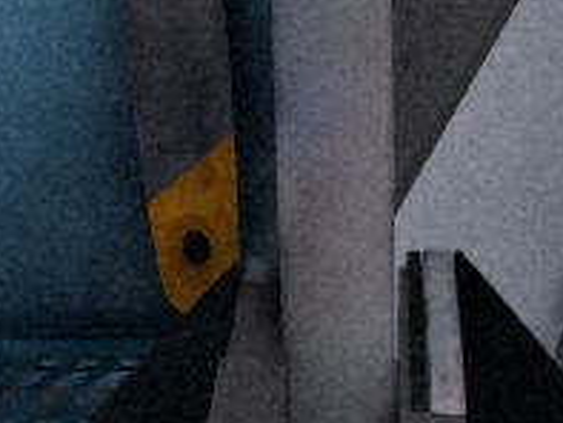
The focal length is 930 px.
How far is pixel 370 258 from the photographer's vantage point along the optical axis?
81mm

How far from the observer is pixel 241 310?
91 mm

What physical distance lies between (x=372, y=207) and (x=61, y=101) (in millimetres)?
169

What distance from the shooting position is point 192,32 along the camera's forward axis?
0.209 m

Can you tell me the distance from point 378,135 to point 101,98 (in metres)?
0.165

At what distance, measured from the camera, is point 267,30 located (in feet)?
0.734

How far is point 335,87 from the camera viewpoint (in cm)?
7.7

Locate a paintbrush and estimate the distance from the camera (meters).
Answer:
[175, 72], 0.211 meters

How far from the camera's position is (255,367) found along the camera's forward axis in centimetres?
8.5

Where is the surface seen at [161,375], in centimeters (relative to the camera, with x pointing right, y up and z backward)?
(-1.0, -1.4, -8.6)

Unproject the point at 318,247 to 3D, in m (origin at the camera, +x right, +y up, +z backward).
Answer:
(0.003, -0.003, -0.081)

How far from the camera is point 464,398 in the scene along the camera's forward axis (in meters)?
0.080

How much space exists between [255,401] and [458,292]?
22mm

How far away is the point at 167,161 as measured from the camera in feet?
0.713
